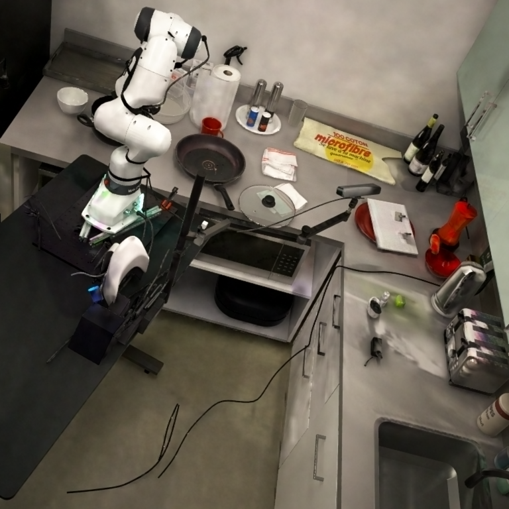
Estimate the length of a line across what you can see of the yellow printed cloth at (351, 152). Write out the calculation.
True size ≈ 46.5 cm
Edge pixels: (299, 133), (387, 165)
Apparent size = √((387 - 299)² + (165 - 133)²) = 94 px
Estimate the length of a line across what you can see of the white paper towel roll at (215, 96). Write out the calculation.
True size ≈ 18.4 cm
Edge pixels: (194, 92), (233, 101)
Apparent size = √((233 - 194)² + (101 - 92)²) = 40 px
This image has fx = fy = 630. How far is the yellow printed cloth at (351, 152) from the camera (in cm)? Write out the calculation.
Depth = focal length · true size / apparent size = 630 · 46.5 / 94 = 311.6 cm
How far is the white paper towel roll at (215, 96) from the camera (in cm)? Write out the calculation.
Depth = focal length · true size / apparent size = 630 · 18.4 / 40 = 289.8 cm
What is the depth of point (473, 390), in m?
2.32
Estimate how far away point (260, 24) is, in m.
2.88
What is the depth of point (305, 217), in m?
2.72
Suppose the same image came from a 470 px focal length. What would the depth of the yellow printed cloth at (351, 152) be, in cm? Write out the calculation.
Depth = focal length · true size / apparent size = 470 · 46.5 / 94 = 232.5 cm
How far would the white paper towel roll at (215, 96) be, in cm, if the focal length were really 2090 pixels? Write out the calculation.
Depth = focal length · true size / apparent size = 2090 · 18.4 / 40 = 961.4 cm
